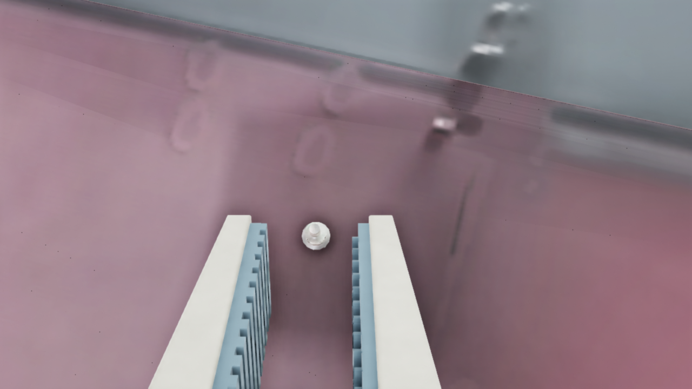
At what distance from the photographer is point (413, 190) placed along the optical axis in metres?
0.174

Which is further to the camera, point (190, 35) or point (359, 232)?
point (190, 35)

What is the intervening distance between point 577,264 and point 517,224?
0.015 m

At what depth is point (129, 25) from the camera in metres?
0.184

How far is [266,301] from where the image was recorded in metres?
0.140

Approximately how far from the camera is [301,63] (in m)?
0.182

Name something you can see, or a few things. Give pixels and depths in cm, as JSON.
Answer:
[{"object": "small white knob", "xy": [314, 231], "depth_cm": 16.2}]

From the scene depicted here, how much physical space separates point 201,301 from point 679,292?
0.349ft

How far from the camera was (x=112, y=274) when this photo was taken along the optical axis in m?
0.170

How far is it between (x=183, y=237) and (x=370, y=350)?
0.249 ft

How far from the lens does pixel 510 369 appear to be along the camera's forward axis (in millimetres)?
165

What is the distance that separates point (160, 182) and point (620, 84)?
108 millimetres

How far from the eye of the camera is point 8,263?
171 millimetres

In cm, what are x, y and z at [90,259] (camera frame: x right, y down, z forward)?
(-5.5, 1.4, 17.1)

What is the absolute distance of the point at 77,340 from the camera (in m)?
0.167

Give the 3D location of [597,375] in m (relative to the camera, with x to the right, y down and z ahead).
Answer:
(0.052, 0.038, 0.165)

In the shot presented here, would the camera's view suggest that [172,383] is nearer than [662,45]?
Yes
